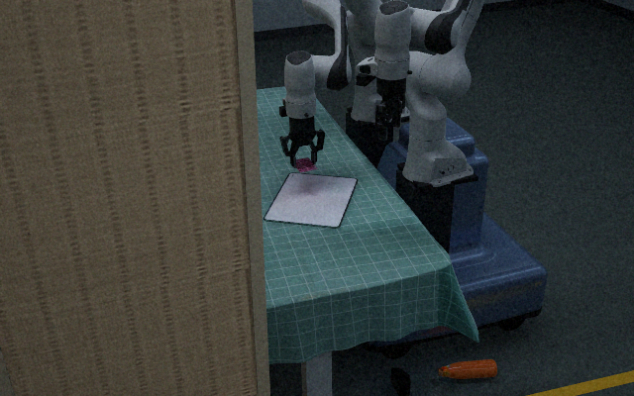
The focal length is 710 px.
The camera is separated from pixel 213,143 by 3.9ft.
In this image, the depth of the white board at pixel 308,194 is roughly 7.2ft.
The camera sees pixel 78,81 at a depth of 3.5ft.
